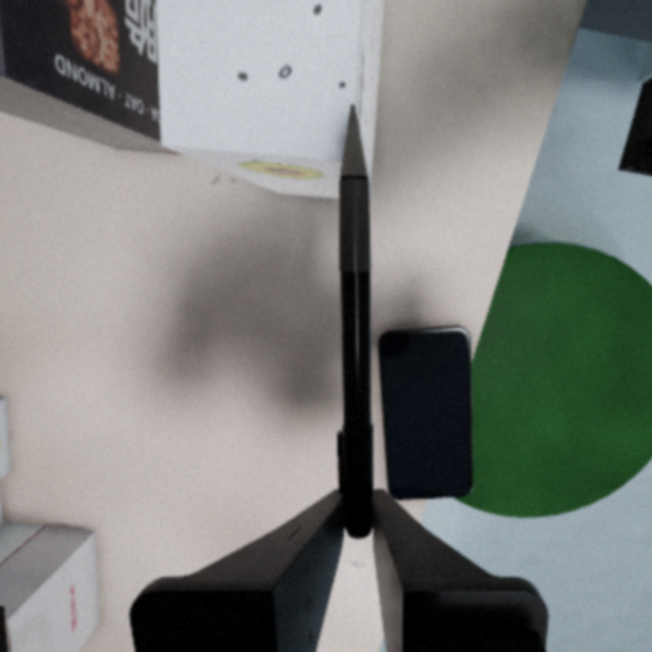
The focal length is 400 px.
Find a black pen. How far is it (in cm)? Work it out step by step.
Location: (357, 515)
Opposite edges: (355, 104), (355, 537)
Size in the image = 537 - 104 = 433 px
Actual size: about 14.1 cm
Distance = focal length * actual size / size in the image = 400 * 14.1 / 433 = 13.0 cm
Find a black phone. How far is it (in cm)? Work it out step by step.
Location: (411, 361)
Opposite edges: (383, 414), (472, 411)
Size in the image = sqrt((472 - 383)^2 + (414 - 411)^2) = 89 px
Actual size: about 7.3 cm
Distance = focal length * actual size / size in the image = 400 * 7.3 / 89 = 32.8 cm
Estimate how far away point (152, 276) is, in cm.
31.4
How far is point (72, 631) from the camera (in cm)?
34.6
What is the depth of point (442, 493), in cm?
34.5
